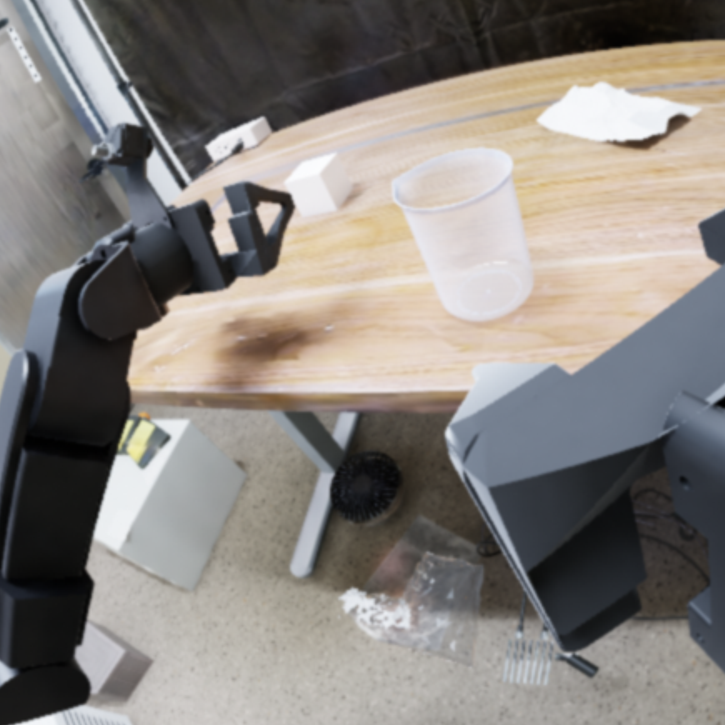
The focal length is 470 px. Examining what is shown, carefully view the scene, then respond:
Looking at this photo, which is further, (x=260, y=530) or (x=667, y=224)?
(x=260, y=530)

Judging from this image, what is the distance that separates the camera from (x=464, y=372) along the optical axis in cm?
28.6

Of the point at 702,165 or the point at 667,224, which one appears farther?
the point at 702,165

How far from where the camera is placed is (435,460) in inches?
50.20

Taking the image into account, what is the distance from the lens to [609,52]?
608 mm

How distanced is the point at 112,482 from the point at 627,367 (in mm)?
1487

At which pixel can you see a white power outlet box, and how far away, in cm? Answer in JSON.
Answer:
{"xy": [249, 135], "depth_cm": 91.1}

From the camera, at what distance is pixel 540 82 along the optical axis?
594 mm

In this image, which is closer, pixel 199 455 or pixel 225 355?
pixel 225 355

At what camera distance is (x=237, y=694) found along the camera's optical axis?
3.284ft

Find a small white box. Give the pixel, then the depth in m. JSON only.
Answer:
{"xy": [322, 190], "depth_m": 0.504}

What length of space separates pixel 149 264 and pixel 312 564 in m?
1.063

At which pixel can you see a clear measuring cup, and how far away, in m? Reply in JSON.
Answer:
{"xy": [462, 189], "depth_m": 0.304}

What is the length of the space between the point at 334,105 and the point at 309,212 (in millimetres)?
500

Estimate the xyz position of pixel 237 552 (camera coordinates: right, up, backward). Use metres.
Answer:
(-0.381, -0.576, -1.320)

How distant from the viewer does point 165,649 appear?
1.161 metres

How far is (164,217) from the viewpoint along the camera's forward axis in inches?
11.88

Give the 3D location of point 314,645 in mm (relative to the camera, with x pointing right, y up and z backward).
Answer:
(-130, -710, -1036)

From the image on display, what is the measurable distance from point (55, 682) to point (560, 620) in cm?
39.8

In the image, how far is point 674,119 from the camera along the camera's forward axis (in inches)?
15.33

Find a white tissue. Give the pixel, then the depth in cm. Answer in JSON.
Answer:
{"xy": [617, 109], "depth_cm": 40.4}
